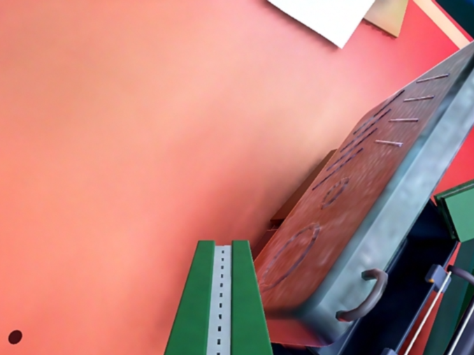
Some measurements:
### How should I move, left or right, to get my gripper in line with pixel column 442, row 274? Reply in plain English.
In this image, pixel column 442, row 274 sits on the gripper's right.

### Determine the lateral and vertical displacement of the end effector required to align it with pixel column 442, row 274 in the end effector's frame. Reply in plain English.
The in-plane displacement from the gripper axis to pixel column 442, row 274 amounts to 10.7 centimetres to the right and 5.5 centimetres down.

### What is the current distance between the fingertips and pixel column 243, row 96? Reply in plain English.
From the fingertips, the distance to pixel column 243, row 96 comes to 13.4 centimetres.

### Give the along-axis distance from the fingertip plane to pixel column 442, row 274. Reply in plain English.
In the pointing direction, the distance still to close between the jaws and pixel column 442, row 274 is 9.6 centimetres.

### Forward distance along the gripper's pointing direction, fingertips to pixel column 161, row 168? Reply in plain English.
To be level with pixel column 161, row 168, the gripper must still advance 9.6 centimetres.

